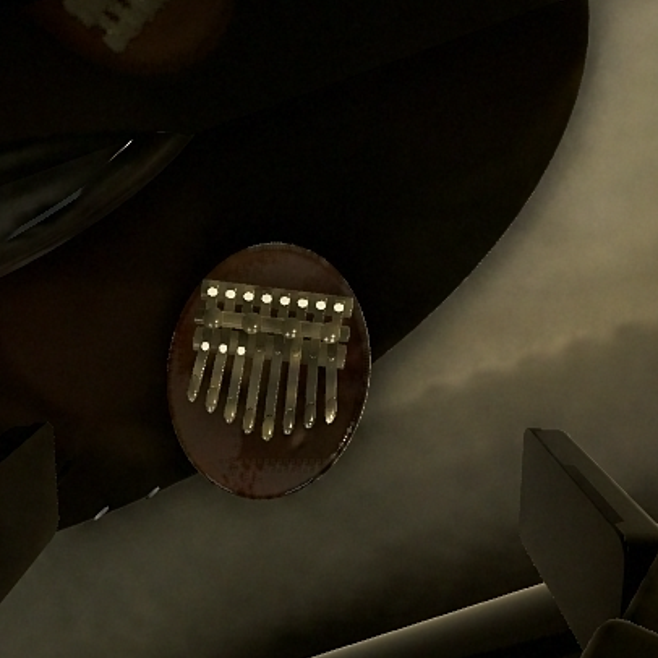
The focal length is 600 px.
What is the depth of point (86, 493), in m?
0.184
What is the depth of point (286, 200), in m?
0.181
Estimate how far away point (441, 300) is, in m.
0.182
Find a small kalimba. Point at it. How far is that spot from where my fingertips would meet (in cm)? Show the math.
Where the fingertips would meet: pixel (290, 446), depth: about 12.3 cm
Small kalimba: pixel (276, 324), depth: about 15.6 cm
Forward = object depth - fingertip depth = 15.6 - 12.3 = 3.3 cm
Right of the fingertips: about -0.6 cm
Down from the fingertips: about -2.2 cm
Total distance = sqrt(forward^2 + right^2 + down^2) = sqrt(3.3^2 + (-0.6)^2 + (-2.2)^2) = 4.0 cm
